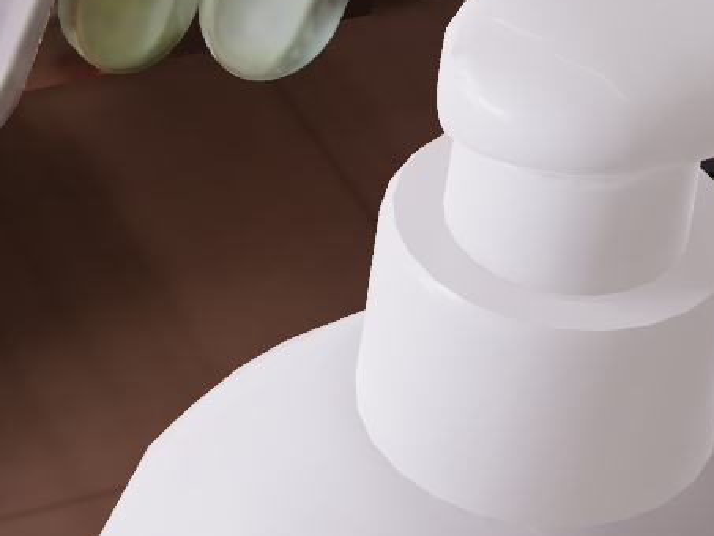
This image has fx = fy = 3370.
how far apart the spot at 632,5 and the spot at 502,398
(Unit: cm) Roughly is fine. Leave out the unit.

4

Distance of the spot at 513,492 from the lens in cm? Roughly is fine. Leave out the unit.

30

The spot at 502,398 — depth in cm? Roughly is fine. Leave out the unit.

29

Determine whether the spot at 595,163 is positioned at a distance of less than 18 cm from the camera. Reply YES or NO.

NO

